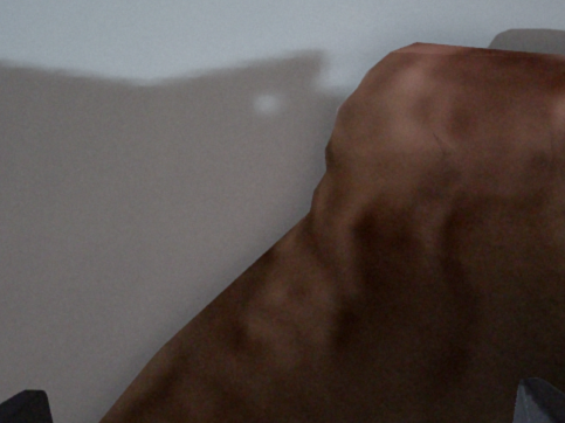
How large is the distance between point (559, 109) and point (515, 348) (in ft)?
0.173

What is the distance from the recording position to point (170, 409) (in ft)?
0.567

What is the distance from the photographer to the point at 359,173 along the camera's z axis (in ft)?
0.538

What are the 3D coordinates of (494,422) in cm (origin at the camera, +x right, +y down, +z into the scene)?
(4.6, 4.6, 15.8)

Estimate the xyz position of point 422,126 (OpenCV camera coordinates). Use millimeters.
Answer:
(31, -19, 162)

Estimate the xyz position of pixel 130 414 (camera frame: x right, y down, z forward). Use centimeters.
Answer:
(-3.5, 4.7, 17.4)

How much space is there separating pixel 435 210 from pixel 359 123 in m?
0.025

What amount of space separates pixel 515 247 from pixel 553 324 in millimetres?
18

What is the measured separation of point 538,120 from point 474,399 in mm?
62

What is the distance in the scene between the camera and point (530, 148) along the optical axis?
6.38 inches

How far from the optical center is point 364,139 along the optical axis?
0.162 m

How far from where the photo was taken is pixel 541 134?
0.527ft

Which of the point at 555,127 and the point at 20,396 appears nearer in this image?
the point at 20,396

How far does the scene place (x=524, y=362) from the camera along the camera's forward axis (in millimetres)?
158

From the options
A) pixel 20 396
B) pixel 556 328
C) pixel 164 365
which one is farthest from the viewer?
pixel 164 365

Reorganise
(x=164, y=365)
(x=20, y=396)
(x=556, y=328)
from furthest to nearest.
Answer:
(x=164, y=365), (x=556, y=328), (x=20, y=396)

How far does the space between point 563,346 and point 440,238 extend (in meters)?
0.034

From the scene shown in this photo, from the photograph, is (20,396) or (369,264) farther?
(369,264)

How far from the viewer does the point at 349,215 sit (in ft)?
0.531

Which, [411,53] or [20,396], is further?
[411,53]

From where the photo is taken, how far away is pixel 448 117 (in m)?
0.161

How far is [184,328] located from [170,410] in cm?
1.9

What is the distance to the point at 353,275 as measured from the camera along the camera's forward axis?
166 millimetres
